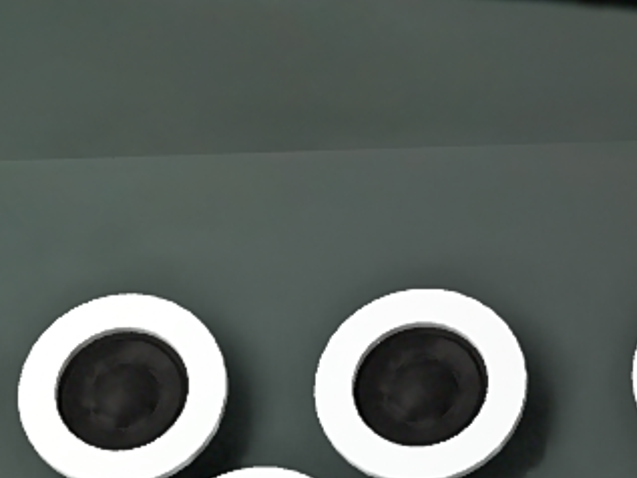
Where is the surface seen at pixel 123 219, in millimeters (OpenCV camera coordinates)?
(-25, -2, 794)

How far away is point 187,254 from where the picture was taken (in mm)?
791

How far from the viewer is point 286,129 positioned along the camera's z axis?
813 millimetres

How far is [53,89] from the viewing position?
0.82 meters

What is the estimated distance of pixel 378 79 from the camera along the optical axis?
815 millimetres

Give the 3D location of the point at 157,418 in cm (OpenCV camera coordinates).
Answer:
(-2.0, 2.3, 77.5)

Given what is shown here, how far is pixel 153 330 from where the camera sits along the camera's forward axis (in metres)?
0.78

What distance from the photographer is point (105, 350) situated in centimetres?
78.0

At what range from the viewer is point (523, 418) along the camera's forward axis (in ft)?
2.54

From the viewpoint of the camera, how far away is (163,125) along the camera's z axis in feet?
2.68

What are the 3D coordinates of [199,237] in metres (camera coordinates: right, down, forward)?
(-0.015, 0.000, 0.791)

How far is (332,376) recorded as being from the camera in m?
0.77
